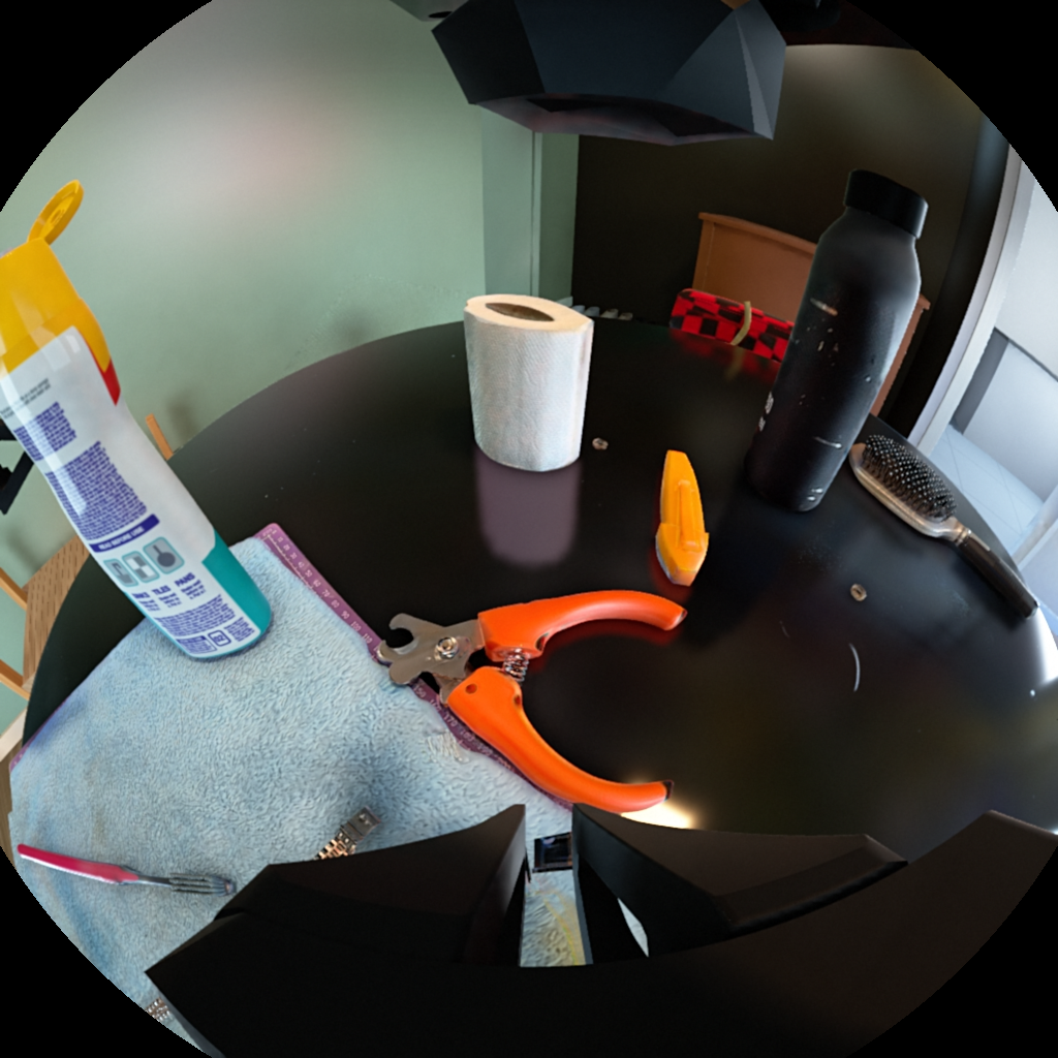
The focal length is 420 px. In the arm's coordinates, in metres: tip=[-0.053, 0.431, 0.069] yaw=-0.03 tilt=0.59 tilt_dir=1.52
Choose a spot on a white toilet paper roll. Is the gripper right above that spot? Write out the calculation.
White toilet paper roll: pixel (508, 333)
Spot straight below the gripper: (538, 832)
Error right in the picture ≈ -0.015 m
Error up in the picture ≈ 0.221 m
Picture right, in the arm's axes = (cos(yaw), sin(yaw)) = (cos(-0.03), sin(-0.03)) = (1.000, -0.030)
Picture up, in the arm's axes = (-sin(yaw), cos(yaw)) = (0.030, 1.000)
Move = error right × picture right + error up × picture up = -0.015 × (1.000, -0.030) + 0.221 × (0.030, 1.000) = (-0.008, 0.221) m
New position = tip + move = (-0.053, 0.431) + (-0.008, 0.221) = (-0.061, 0.652) m
Length of the move = √((-0.008)² + 0.221²) = 0.221 m
Lined up (within 0.02 m)? 0.221 ≥ 0.02, so no
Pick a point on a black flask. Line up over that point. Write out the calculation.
Black flask: pixel (858, 341)
Spot straight below the gripper: (538, 832)
Error right in the picture ≈ 0.176 m
Error up in the picture ≈ 0.183 m
Picture right, in the arm's axes = (cos(yaw), sin(yaw)) = (cos(-0.03), sin(-0.03)) = (1.000, -0.030)
Picture up, in the arm's axes = (-sin(yaw), cos(yaw)) = (0.030, 1.000)
Move = error right × picture right + error up × picture up = 0.176 × (1.000, -0.030) + 0.183 × (0.030, 1.000) = (0.181, 0.178) m
New position = tip + move = (-0.053, 0.431) + (0.181, 0.178) = (0.128, 0.609) m
Length of the move = √(0.181² + 0.178²) = 0.254 m
Lined up to begin with (within 0.02 m)? 0.254 ≥ 0.02, so no
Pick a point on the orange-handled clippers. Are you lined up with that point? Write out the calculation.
Orange-handled clippers: pixel (500, 633)
Spot straight below the gripper: (538, 832)
Error right in the picture ≈ -0.017 m
Error up in the picture ≈ 0.088 m
Picture right, in the arm's axes = (cos(yaw), sin(yaw)) = (cos(-0.03), sin(-0.03)) = (1.000, -0.030)
Picture up, in the arm's axes = (-sin(yaw), cos(yaw)) = (0.030, 1.000)
Move = error right × picture right + error up × picture up = -0.017 × (1.000, -0.030) + 0.088 × (0.030, 1.000) = (-0.014, 0.089) m
New position = tip + move = (-0.053, 0.431) + (-0.014, 0.089) = (-0.067, 0.520) m
Length of the move = √((-0.014)² + 0.089²) = 0.090 m
Lined up (within 0.02 m)? 0.090 ≥ 0.02, so no
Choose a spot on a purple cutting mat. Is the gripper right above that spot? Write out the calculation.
Purple cutting mat: pixel (278, 545)
Spot straight below the gripper: (538, 832)
Error right in the picture ≈ -0.160 m
Error up in the picture ≈ 0.146 m
Picture right, in the arm's axes = (cos(yaw), sin(yaw)) = (cos(-0.03), sin(-0.03)) = (1.000, -0.030)
Picture up, in the arm's axes = (-sin(yaw), cos(yaw)) = (0.030, 1.000)
Move = error right × picture right + error up × picture up = -0.160 × (1.000, -0.030) + 0.146 × (0.030, 1.000) = (-0.156, 0.151) m
New position = tip + move = (-0.053, 0.431) + (-0.156, 0.151) = (-0.209, 0.582) m
Length of the move = √((-0.156)² + 0.151²) = 0.217 m
Lined up (within 0.02 m)? 0.217 ≥ 0.02, so no
